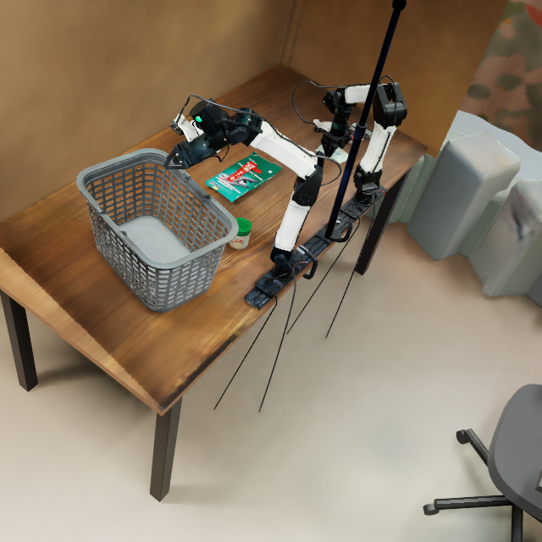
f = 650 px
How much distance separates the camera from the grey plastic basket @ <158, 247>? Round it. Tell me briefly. Roughly 2.0 m from the viewpoint.
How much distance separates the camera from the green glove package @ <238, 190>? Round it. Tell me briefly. Roughly 2.3 m from the viewpoint.
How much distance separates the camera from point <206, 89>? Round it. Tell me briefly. Roughly 2.6 m from the viewpoint.
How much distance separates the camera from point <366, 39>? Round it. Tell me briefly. Roughly 2.6 m from the viewpoint.
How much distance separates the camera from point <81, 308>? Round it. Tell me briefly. Roughly 1.9 m from the viewpoint.
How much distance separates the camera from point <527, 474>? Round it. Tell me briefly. Roughly 2.0 m from the viewpoint.
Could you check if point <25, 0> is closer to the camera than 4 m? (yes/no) Yes.
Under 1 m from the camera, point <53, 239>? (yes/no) No.
